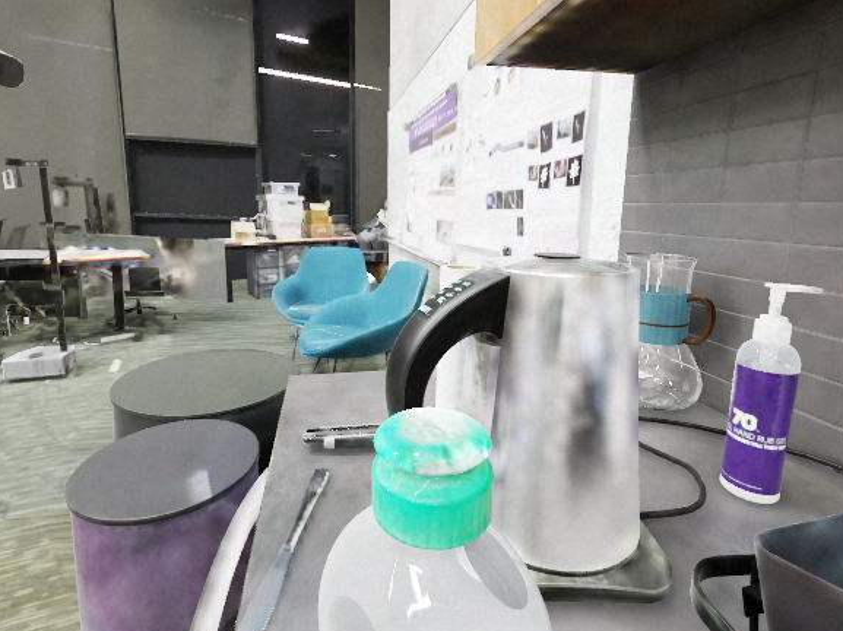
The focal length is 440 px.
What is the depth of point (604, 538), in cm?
31.7
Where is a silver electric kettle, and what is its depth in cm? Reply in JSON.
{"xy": [580, 438], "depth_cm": 30.9}
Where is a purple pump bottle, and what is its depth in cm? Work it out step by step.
Position in the image: (748, 449)
Opposite edges: (746, 500), (771, 345)
Size in the image = √((771 - 746)² + (500 - 345)²) = 157 px
Real size ≈ 15.5 cm
Distance = focal length · real size / size in the image = 440 · 15.5 / 157 = 43.4 cm
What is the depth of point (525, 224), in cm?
148.3
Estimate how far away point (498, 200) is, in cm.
171.0
